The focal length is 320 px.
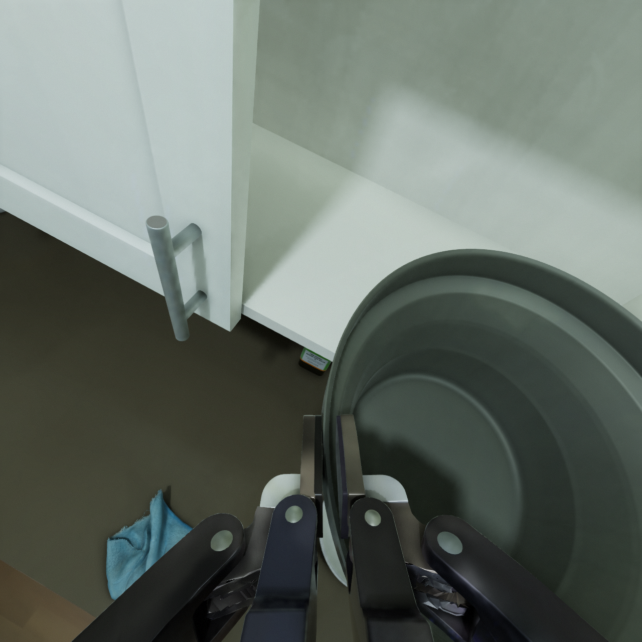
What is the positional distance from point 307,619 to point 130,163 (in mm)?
256

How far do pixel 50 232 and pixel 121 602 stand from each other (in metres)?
0.371

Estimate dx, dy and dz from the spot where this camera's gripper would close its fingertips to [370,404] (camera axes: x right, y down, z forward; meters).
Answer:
(0.035, 0.019, 0.115)

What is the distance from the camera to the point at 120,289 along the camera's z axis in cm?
80.4

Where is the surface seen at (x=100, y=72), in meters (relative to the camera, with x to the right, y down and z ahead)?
(-0.120, -0.135, 0.173)

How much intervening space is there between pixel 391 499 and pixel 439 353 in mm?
167

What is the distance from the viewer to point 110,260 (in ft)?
1.013

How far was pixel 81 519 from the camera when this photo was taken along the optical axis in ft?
1.792

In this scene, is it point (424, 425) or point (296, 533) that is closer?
point (296, 533)

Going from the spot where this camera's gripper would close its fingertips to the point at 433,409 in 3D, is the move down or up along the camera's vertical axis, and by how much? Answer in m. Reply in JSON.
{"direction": "down", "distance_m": 0.026}

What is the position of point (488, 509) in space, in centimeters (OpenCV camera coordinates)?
(12.0, 13.6, 22.8)

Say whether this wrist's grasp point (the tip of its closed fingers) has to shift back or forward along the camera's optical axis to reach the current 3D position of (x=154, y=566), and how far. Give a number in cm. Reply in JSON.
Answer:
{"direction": "back", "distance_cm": 5.7}

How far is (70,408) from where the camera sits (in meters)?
0.634

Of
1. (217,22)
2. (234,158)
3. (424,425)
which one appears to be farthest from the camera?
(424,425)

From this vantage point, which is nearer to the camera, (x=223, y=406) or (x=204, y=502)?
(x=204, y=502)

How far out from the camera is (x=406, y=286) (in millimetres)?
187

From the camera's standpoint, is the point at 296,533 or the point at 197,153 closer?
the point at 296,533

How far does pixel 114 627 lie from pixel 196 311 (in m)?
0.268

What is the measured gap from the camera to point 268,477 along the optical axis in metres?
0.650

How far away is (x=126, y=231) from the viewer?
0.896 ft

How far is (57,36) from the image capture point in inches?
6.61

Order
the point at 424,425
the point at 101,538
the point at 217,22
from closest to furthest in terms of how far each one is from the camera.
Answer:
the point at 217,22 → the point at 424,425 → the point at 101,538

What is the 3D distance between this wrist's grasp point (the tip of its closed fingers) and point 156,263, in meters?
0.154

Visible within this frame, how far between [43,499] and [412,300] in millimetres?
720

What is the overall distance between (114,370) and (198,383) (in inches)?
6.99

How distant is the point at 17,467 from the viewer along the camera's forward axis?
0.564 m

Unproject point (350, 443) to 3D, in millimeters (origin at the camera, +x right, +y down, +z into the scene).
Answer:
(10, 43, 111)
